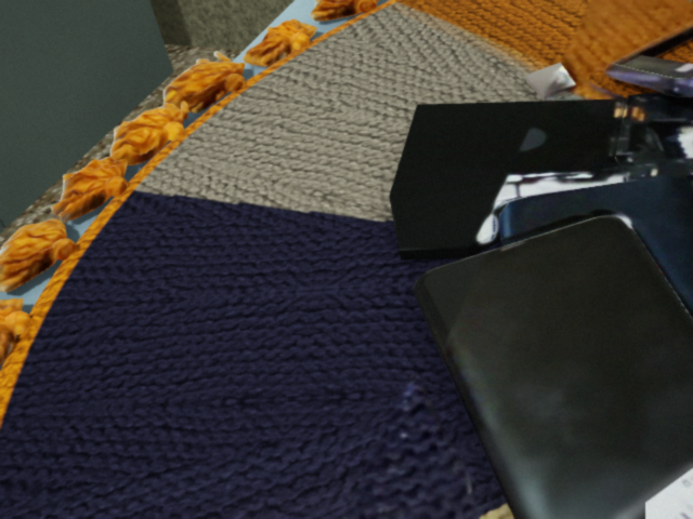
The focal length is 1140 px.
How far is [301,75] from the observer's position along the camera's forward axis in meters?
0.530

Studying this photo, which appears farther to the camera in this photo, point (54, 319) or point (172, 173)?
point (172, 173)

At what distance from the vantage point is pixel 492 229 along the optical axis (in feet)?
1.317

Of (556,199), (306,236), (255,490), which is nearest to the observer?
(255,490)

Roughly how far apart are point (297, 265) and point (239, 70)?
0.160 meters

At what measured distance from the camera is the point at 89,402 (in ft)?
1.246

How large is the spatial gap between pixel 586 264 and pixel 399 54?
19.6cm

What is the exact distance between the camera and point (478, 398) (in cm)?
33.3

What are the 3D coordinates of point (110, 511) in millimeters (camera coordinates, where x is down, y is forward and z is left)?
(75, 339, 70)

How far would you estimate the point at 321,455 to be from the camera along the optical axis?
1.117 feet

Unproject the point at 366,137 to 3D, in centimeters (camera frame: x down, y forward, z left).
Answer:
(-5.1, 47.5, -0.8)

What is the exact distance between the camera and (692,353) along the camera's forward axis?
326 millimetres

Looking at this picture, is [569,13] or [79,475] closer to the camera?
[79,475]

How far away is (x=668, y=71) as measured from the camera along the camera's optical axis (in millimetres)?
442

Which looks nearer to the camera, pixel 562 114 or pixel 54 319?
pixel 54 319

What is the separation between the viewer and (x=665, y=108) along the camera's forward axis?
434 mm

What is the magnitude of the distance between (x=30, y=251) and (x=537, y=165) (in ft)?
0.659

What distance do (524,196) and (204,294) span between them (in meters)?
0.121

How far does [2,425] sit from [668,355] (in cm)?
21.5

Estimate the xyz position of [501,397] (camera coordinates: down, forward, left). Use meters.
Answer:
(0.040, 0.331, -0.045)

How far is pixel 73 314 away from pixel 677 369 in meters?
0.218

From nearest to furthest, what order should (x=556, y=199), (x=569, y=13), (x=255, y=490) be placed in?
(x=255, y=490) < (x=556, y=199) < (x=569, y=13)

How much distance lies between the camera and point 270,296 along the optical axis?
40.5cm
